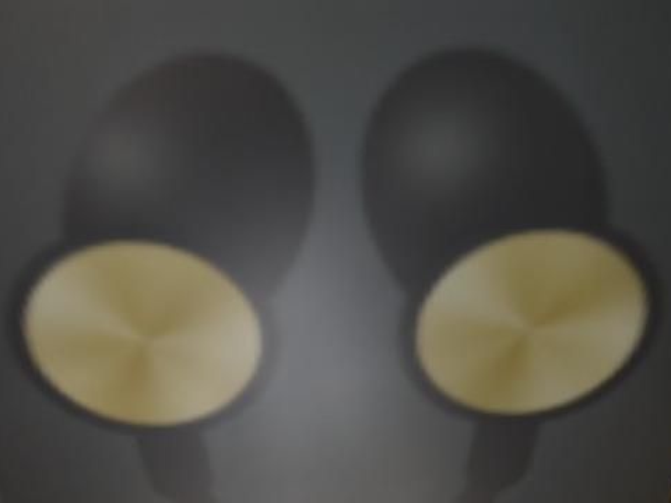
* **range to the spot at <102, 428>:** 6.9 cm
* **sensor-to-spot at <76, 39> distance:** 4.9 cm
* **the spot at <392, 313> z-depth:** 6.3 cm
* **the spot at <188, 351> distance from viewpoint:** 6.4 cm
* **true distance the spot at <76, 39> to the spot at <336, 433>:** 4.2 cm
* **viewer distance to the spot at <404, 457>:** 7.2 cm
